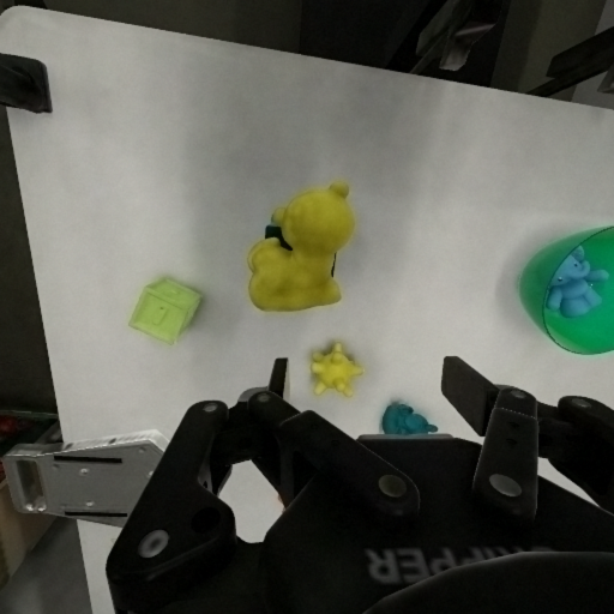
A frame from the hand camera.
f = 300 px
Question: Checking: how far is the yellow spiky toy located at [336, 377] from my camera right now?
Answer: It's 38cm away.

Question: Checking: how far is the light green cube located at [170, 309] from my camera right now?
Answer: It's 34cm away.

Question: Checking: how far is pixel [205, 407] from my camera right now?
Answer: It's 10cm away.

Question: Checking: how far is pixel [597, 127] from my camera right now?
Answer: It's 35cm away.

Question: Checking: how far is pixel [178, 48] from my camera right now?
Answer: It's 31cm away.

